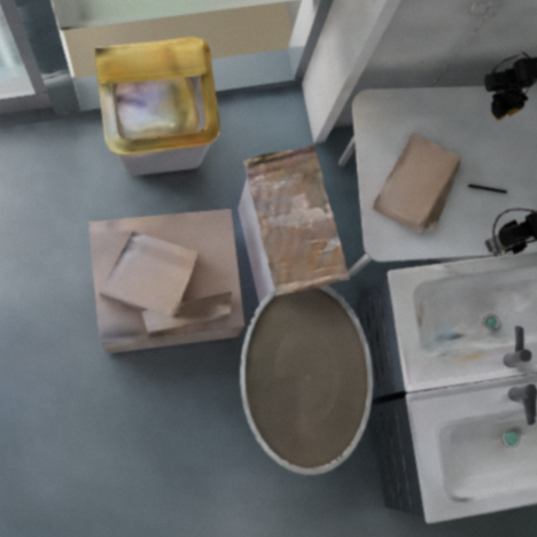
What does the tall box near (302, 258) measure across?
25cm

The brown cardboard box near (425, 196): how wide?
21cm

Quick question, how long is the tall box near (302, 258)?
48cm

Determine the length of the brown cardboard box near (425, 196).
30cm

What's the distance to the brown cardboard box near (425, 196) from the camera position?
359cm

